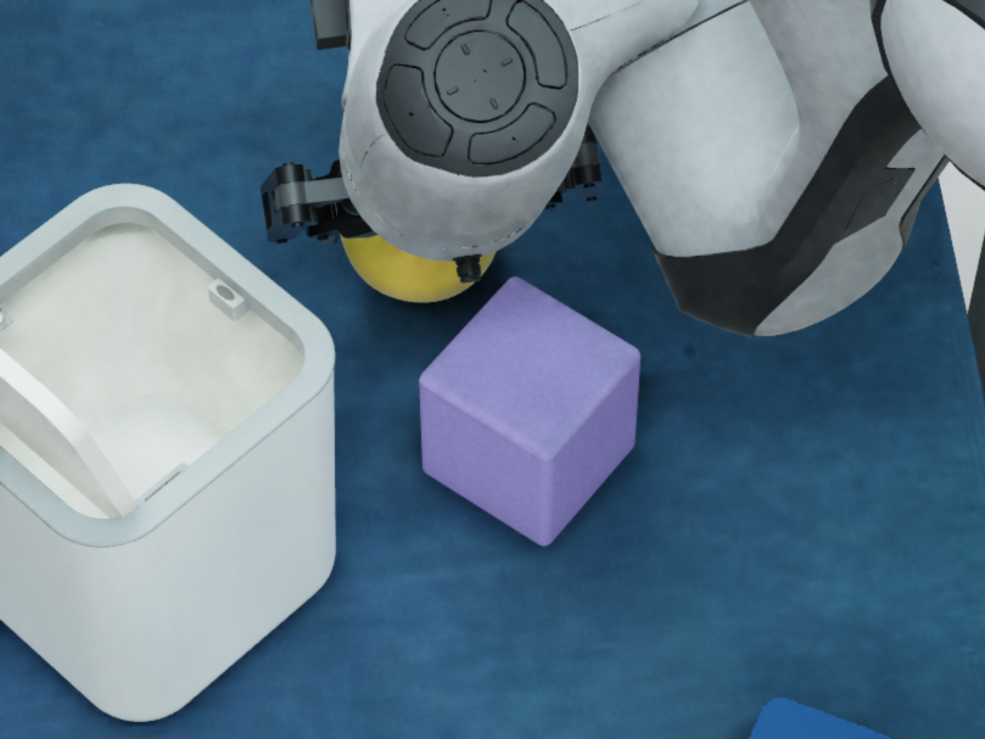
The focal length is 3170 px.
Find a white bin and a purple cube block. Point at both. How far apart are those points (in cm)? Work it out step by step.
White bin: at (173, 472), depth ≈ 123.8 cm
Purple cube block: at (503, 397), depth ≈ 135.8 cm
Offset across the image ≈ 12.8 cm
Depth offset = 135.8 − 123.8 = 12.0 cm
Distance = √(offset across the image² + depth offset²) = √(12.8² + 12.0²) = 17.5 cm
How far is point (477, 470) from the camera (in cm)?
139.0
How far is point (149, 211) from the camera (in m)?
1.294
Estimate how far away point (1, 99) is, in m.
1.534
